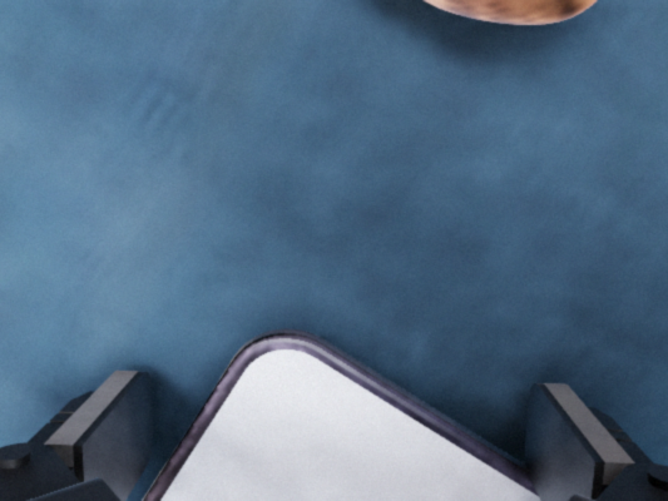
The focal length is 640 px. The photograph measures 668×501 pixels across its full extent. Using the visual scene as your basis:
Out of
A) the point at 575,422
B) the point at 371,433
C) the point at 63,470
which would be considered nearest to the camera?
the point at 63,470

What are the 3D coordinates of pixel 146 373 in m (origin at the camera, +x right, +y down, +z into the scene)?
(-0.041, 0.027, 0.141)

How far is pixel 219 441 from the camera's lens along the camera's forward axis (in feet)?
0.467

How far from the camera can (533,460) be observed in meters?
0.141

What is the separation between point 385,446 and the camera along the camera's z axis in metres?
0.142

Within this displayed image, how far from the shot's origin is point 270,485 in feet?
0.473

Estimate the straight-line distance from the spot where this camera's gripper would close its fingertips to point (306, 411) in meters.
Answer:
0.013

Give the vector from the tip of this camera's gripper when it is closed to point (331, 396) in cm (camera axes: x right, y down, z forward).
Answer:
(-0.2, -0.5, -1.2)

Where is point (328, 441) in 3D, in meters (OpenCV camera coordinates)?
(-0.001, 0.042, 0.142)

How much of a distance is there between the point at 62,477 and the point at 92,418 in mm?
22

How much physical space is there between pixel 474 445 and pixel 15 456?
0.300ft

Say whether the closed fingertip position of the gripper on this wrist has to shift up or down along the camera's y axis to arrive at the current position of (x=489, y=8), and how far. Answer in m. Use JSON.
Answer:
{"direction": "up", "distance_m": 0.074}

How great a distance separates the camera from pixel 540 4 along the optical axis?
0.098 meters

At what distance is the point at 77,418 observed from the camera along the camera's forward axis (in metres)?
0.117

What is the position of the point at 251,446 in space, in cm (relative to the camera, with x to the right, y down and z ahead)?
(-1.8, 4.4, 14.2)

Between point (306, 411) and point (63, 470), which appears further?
point (306, 411)

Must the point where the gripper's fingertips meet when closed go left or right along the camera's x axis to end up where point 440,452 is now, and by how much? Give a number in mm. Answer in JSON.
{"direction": "right", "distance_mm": 23}

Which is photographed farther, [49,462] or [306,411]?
[306,411]

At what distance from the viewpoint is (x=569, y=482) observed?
0.119 meters

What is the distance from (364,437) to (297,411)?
0.052 ft

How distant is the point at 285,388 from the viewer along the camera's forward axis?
0.140m

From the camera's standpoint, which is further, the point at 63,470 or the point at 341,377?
the point at 341,377

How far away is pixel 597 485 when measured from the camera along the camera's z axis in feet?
0.354

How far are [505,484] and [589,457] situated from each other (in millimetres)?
38

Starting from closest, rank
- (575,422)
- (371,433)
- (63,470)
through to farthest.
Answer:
1. (63,470)
2. (575,422)
3. (371,433)

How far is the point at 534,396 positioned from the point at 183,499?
82 millimetres

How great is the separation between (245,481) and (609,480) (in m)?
0.076
